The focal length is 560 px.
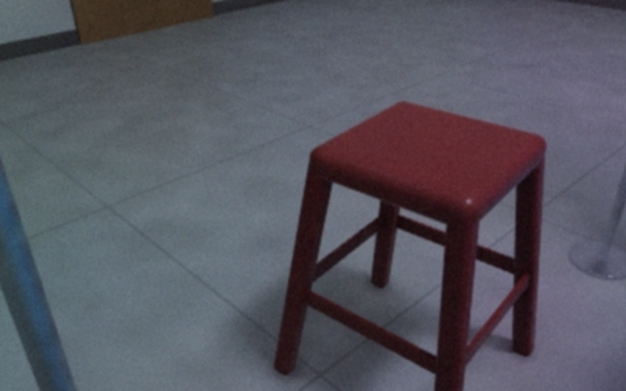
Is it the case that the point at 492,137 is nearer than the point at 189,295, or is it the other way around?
the point at 492,137

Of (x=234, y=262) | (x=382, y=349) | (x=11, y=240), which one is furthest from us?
(x=234, y=262)

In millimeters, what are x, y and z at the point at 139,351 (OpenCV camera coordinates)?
(-346, 310, 1105)

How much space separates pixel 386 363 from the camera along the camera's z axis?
1079 millimetres

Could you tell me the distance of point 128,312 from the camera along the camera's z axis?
120.3cm

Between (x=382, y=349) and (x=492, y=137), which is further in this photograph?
(x=382, y=349)

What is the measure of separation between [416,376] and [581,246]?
1.988 ft

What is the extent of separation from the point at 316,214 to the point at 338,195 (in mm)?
758

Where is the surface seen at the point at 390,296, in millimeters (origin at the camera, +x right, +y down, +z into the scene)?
(170, 224, 1248)

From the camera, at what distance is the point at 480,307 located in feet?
3.995

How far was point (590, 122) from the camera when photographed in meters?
2.074

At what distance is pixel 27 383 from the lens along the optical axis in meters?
1.032

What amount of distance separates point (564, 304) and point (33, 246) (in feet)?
4.172

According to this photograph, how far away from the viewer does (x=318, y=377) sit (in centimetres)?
104.9

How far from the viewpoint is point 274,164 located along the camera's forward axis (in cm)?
180.5

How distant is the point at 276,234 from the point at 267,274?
0.554 feet

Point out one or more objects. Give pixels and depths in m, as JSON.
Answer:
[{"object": "red stool", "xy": [480, 173], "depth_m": 0.767}]

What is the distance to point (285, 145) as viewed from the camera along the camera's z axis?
1924 millimetres
